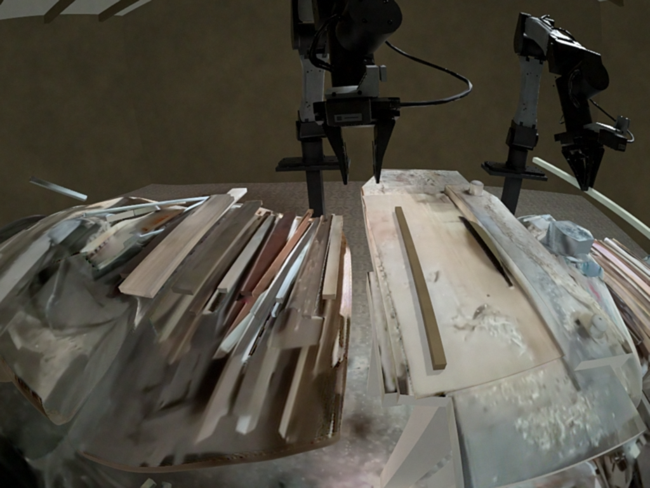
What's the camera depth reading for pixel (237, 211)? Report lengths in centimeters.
Maybe 62.1 cm.
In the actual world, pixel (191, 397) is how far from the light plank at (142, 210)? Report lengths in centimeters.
Somewhere around 33.0 cm.
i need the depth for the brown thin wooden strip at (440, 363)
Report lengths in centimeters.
That's 22.3 cm.
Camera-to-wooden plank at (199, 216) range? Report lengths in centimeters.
I'd estimate 50.5 cm.
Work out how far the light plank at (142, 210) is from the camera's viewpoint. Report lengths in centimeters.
43.6 cm from the camera.
